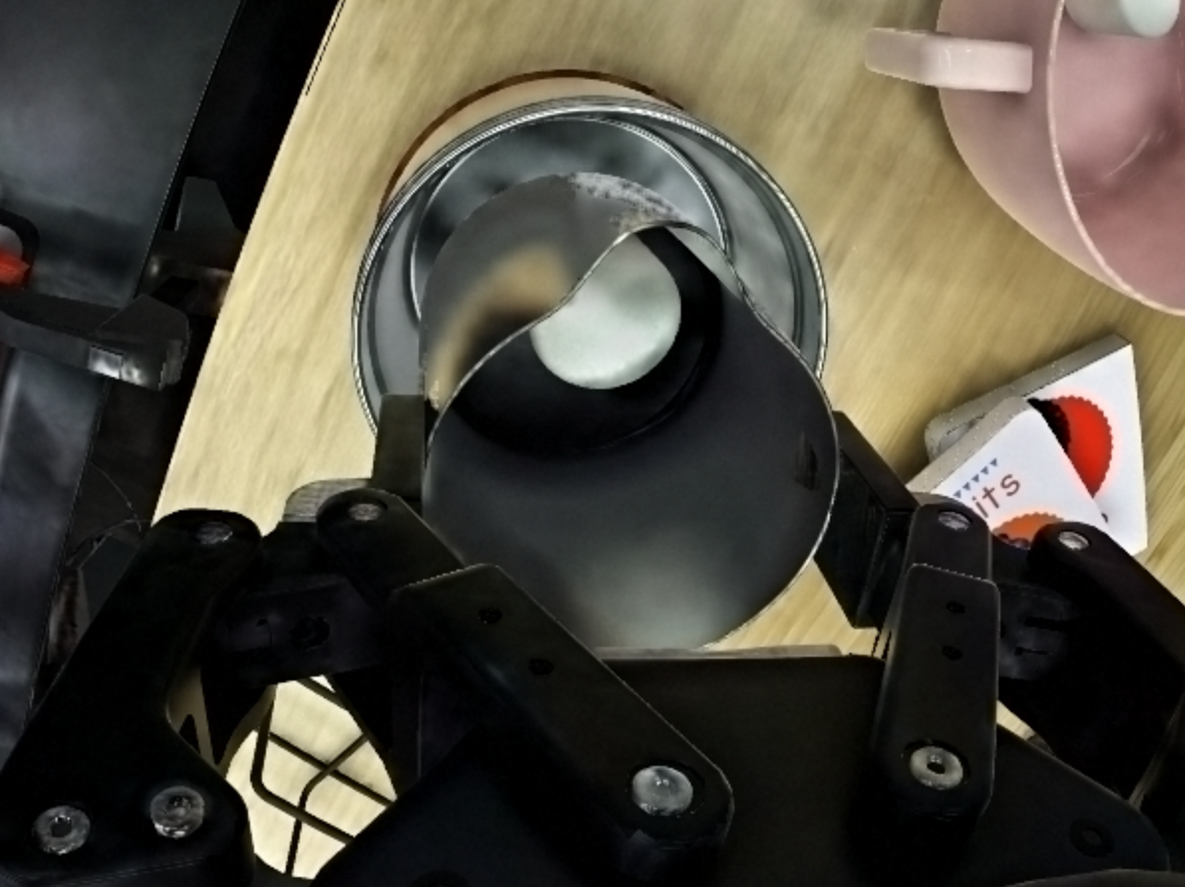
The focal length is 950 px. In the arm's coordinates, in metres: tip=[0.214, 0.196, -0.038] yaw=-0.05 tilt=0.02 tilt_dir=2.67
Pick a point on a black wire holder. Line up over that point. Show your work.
Black wire holder: at (259, 766)
Going straight down, the gripper lands at: (596, 385)
Error right in the image ≈ -0.080 m
Error up in the image ≈ -0.127 m
Image right, in the arm's axes = (cos(yaw), sin(yaw)) = (cos(-0.05), sin(-0.05)) = (0.999, -0.050)
Image up, in the arm's axes = (-sin(yaw), cos(yaw)) = (0.050, 0.999)
Move = error right × image right + error up × image up = -0.080 × (0.999, -0.050) + (-0.127) × (0.050, 0.999) = (-0.086, -0.123) m
Target = tip + move = (0.214, 0.196) + (-0.086, -0.123) = (0.128, 0.073) m
Distance to move = √((-0.086)² + (-0.123)²) = 0.150 m
Already lined up (within 0.02 m)? 0.150 ≥ 0.02, so no
